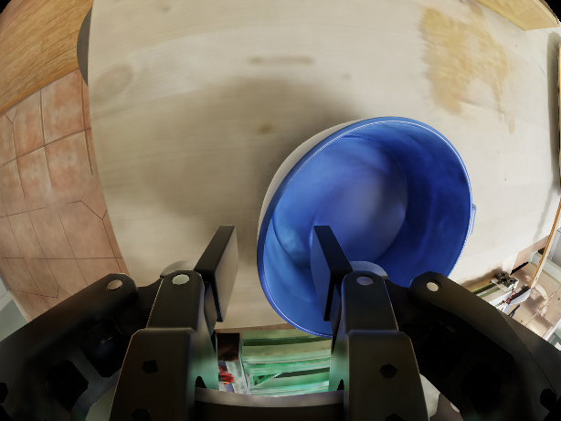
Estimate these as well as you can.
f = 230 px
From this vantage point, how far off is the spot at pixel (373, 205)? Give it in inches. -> 5.2 in
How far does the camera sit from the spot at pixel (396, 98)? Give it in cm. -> 11.5 cm
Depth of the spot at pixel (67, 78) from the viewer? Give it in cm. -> 72.0 cm
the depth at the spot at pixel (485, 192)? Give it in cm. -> 14.7 cm
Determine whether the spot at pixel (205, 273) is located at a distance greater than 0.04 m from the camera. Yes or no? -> Yes
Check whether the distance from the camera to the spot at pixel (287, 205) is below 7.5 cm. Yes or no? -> No
